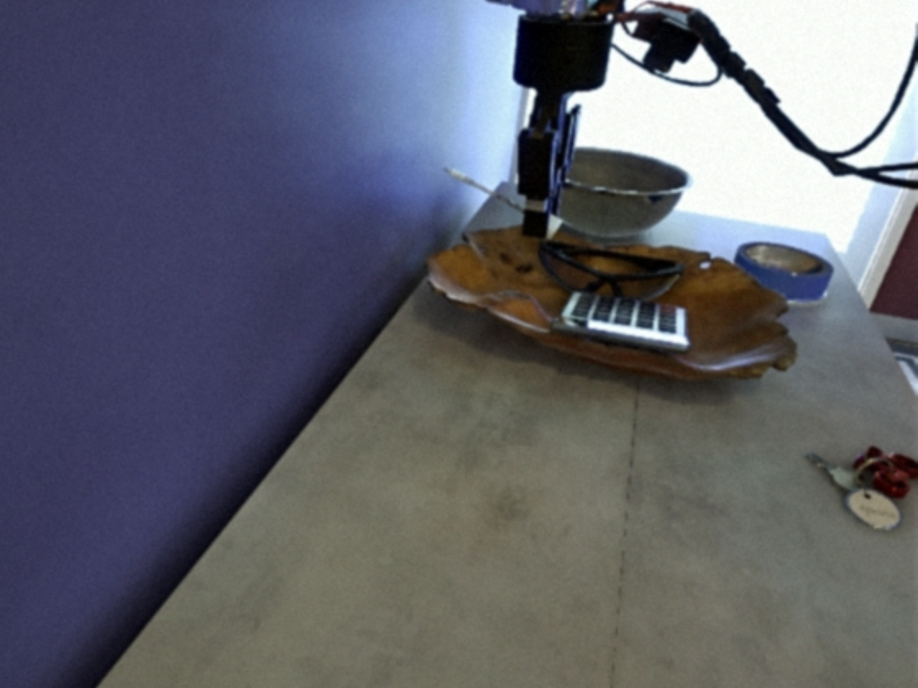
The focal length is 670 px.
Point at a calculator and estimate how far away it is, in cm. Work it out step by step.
Location: (588, 321)
Edge pixels: (561, 309), (687, 332)
Size in the image = sqrt((687 - 561)^2 + (332 - 309)^2) = 128 px
Actual size ≈ 10.3 cm
Depth = focal length * actual size / size in the image = 670 * 10.3 / 128 = 53.9 cm
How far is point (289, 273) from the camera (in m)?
0.438
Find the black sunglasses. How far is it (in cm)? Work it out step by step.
Location: (572, 276)
Edge pixels: (540, 262), (674, 284)
Size in the image = sqrt((674 - 540)^2 + (284 - 262)^2) = 136 px
Actual size ≈ 12.6 cm
Depth = focal length * actual size / size in the image = 670 * 12.6 / 136 = 62.1 cm
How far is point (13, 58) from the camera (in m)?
0.209
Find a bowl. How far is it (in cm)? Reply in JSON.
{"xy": [614, 208], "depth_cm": 77.5}
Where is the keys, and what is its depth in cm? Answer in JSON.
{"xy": [873, 509], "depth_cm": 43.3}
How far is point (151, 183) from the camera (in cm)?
28.5
